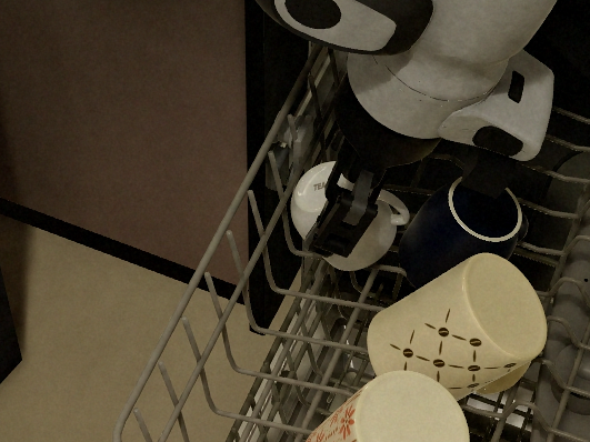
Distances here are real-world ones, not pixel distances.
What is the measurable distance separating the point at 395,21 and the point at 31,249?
1.00 meters

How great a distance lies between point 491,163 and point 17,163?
2.626 ft

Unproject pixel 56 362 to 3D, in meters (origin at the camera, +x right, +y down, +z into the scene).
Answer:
(-0.258, 0.153, 1.703)

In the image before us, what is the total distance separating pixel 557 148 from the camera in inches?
66.95

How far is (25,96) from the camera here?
156.4cm

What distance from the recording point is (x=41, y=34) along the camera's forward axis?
1.47 m

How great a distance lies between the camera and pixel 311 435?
1.05m

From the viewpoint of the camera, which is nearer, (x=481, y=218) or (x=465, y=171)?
(x=465, y=171)

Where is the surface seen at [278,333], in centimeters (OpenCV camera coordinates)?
(-1.2, 8.1, 113.3)

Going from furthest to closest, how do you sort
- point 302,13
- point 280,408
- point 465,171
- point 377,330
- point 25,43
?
1. point 25,43
2. point 280,408
3. point 377,330
4. point 465,171
5. point 302,13

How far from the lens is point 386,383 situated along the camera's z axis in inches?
39.22

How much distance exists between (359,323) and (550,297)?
1.142 ft

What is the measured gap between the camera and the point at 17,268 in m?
1.77

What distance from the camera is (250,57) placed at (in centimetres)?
136.6

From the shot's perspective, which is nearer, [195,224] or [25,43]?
[25,43]

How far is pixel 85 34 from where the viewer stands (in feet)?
4.74

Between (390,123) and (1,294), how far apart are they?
72.7cm
